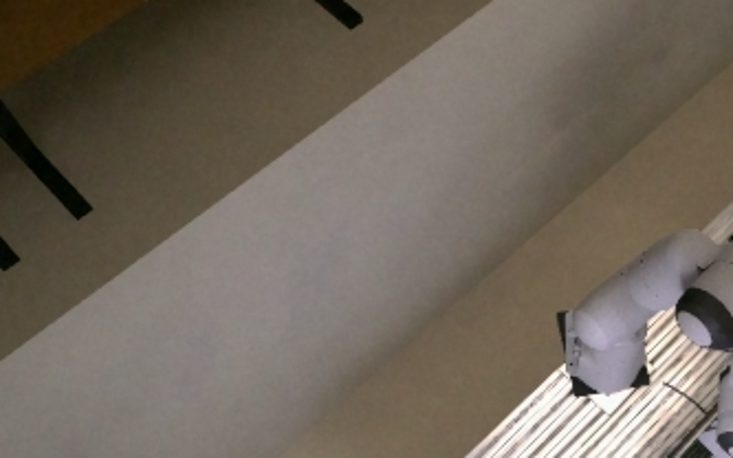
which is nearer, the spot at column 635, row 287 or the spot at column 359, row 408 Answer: the spot at column 635, row 287
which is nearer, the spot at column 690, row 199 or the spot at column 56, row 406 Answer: the spot at column 56, row 406
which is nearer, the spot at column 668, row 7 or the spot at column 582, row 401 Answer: the spot at column 582, row 401
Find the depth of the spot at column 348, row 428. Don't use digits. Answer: two hundred seventy-nine centimetres
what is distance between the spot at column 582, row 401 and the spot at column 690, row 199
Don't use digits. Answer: one hundred fifty-one centimetres
